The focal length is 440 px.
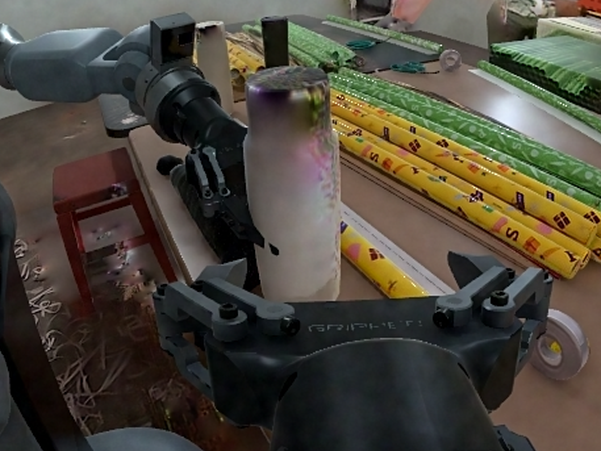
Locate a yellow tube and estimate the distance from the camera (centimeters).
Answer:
(567, 222), 47.1 centimeters

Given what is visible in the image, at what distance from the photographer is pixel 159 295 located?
0.506ft

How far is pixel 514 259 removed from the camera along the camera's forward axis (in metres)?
0.484

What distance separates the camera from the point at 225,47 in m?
0.834

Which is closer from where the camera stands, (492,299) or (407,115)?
(492,299)

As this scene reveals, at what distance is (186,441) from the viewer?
85.8 cm

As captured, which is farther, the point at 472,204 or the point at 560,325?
the point at 472,204

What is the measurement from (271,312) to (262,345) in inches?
0.41

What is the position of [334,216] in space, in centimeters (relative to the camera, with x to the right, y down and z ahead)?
(2.5, -0.7, 32.5)

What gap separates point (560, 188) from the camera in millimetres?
526

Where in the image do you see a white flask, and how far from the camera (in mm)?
(293, 134), 276 mm

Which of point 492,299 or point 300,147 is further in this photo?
point 300,147

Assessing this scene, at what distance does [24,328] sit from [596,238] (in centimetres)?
64.3

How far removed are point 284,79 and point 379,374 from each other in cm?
23.5

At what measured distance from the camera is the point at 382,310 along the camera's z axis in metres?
0.136

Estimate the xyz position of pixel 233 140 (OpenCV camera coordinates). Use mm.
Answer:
(-61, -76, 390)

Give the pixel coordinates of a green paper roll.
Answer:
(596,132)

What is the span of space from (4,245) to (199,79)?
25.7 cm

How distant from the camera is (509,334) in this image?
0.111 meters

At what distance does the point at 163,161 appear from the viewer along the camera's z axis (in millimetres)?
712
